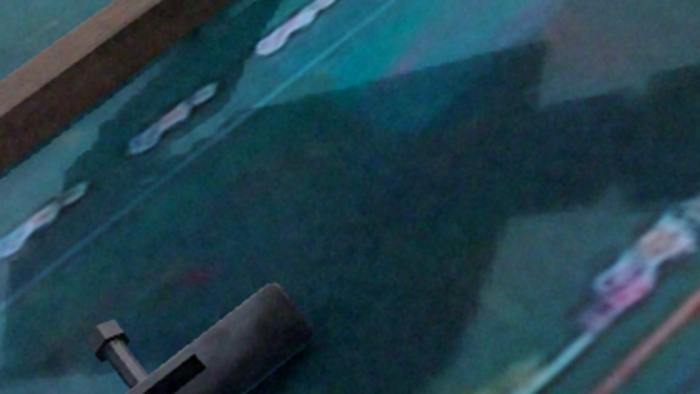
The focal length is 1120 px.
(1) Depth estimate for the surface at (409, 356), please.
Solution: 325 mm
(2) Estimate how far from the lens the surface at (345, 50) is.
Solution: 486 mm
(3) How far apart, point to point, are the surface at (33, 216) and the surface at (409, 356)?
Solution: 230 mm
